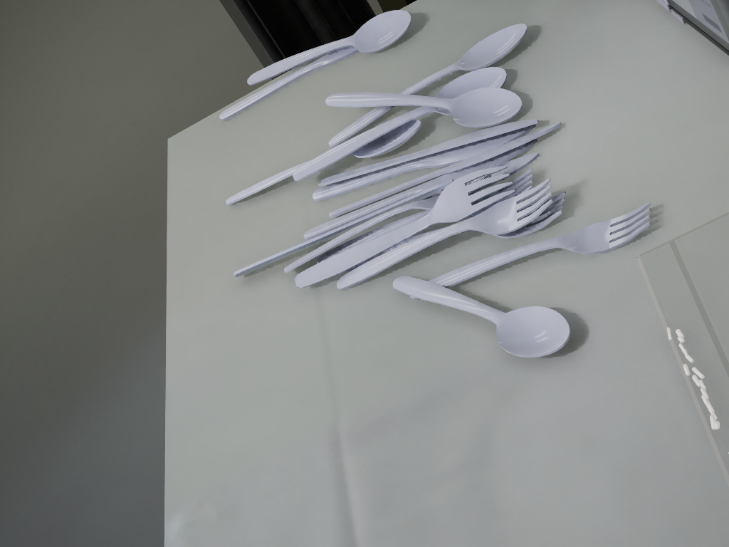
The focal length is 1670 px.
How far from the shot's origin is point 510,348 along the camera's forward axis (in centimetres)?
85.6

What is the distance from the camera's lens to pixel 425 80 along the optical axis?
3.566 feet

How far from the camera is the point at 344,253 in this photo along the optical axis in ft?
3.224

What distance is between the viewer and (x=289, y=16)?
4.875ft

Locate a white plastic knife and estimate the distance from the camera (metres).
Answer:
(427,177), 1.010 metres

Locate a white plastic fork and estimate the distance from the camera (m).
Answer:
(449, 200), 0.950 m

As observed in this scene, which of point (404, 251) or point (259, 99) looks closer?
point (404, 251)

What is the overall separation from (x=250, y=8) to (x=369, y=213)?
50.7 centimetres

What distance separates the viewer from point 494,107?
1035 millimetres

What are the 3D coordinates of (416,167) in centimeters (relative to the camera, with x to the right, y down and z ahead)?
(3.2, -6.6, 103.2)

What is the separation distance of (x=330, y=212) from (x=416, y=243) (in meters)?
0.102

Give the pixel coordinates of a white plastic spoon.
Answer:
(474, 104)

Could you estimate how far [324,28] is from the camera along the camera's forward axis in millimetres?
1487

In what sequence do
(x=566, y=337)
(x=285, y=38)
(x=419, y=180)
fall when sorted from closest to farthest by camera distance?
1. (x=566, y=337)
2. (x=419, y=180)
3. (x=285, y=38)

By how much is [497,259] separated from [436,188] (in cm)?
8.5

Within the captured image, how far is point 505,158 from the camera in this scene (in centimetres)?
98.6

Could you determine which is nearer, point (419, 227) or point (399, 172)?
point (419, 227)

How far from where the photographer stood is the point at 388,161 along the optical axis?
41.24 inches

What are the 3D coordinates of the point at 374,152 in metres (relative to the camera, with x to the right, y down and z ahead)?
(0.006, -0.077, 1.066)

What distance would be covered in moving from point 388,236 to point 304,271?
5.6 centimetres
